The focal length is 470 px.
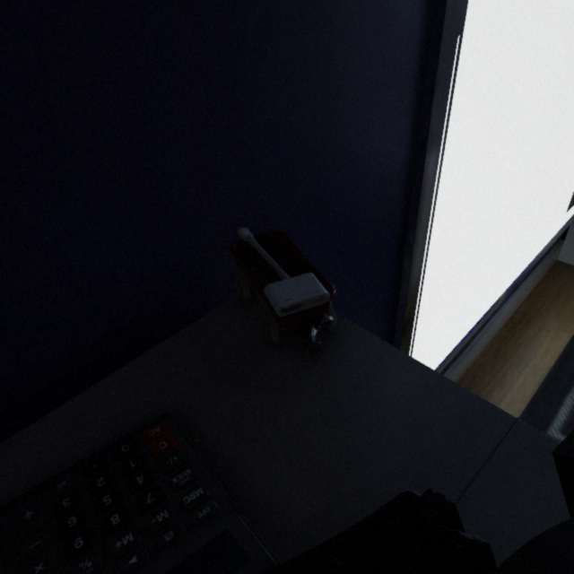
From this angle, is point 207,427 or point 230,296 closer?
point 207,427

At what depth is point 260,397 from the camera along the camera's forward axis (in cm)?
31.0

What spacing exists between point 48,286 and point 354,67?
0.341 metres

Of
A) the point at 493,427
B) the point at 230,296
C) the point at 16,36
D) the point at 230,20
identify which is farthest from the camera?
the point at 230,296

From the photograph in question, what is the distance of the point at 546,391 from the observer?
3.956ft

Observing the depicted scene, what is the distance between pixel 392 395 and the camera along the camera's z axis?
12.03 inches

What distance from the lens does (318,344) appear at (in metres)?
0.310

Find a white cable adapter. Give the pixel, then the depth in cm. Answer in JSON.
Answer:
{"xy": [302, 292], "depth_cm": 31.1}

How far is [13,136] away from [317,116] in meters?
0.269

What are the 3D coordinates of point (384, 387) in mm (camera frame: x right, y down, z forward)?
(64, 66, 311)

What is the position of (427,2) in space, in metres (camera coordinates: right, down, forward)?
(0.150, -0.303, 0.501)

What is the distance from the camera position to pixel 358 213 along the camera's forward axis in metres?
0.571

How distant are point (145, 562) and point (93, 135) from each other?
243 millimetres

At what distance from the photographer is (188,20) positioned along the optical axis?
0.313m

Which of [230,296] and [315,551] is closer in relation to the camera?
[315,551]

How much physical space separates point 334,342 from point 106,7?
0.257m

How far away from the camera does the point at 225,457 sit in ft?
0.909

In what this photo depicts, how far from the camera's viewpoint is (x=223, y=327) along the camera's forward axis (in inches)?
14.36
